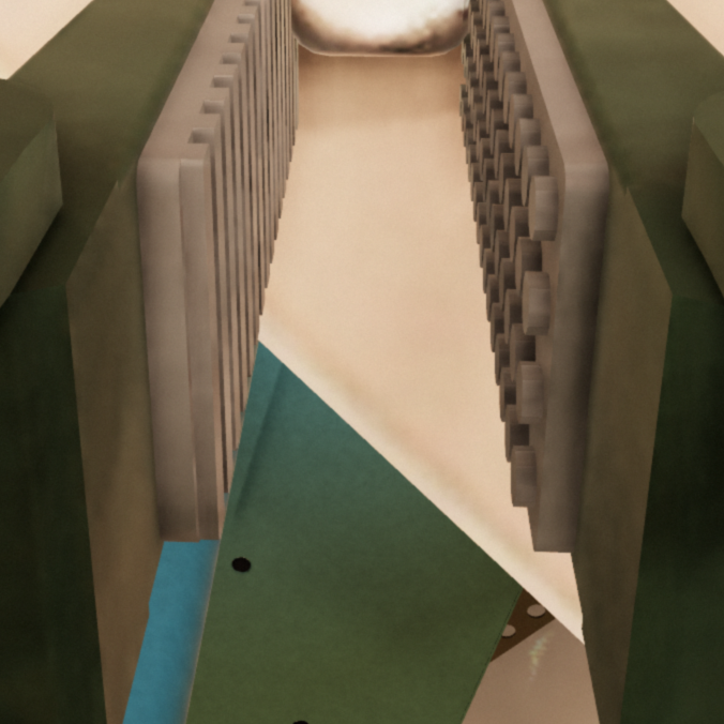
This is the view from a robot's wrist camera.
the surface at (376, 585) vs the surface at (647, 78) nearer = the surface at (647, 78)
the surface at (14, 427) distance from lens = 0.049 m
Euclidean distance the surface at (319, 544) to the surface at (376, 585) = 0.045 m
